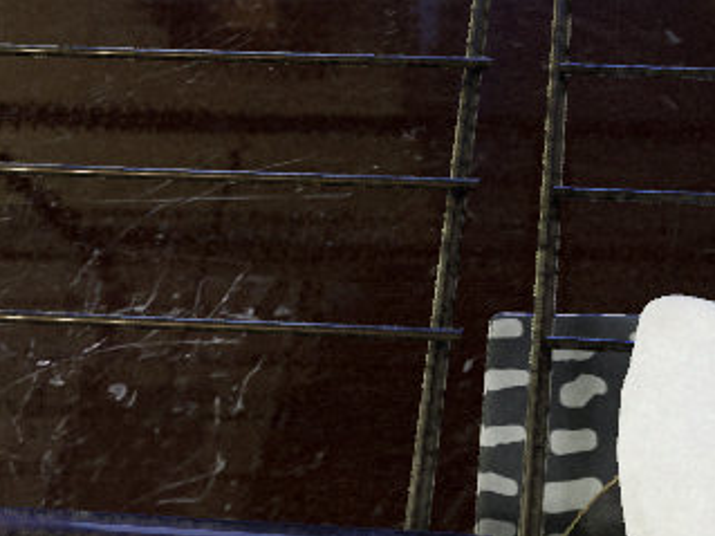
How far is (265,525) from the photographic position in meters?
0.13

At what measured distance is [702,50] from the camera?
32.2cm

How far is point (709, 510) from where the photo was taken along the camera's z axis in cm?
8.3

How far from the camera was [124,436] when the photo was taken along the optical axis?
11.86 inches

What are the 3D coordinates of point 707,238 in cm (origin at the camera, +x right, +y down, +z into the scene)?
(13.1, -1.0, 28.4)

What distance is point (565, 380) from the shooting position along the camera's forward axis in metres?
0.14

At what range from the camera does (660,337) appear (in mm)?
103

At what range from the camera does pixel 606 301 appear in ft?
0.93

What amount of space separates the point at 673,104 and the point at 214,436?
0.21m

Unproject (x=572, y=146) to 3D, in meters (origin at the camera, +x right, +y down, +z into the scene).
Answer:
(0.087, -0.049, 0.314)

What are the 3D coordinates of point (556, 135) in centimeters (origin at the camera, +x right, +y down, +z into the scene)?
(3.9, -2.6, 15.3)

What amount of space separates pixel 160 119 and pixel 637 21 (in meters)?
0.21

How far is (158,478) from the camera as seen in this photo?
0.29 meters

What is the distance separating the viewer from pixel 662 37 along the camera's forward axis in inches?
12.95

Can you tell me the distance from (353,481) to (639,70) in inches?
6.81
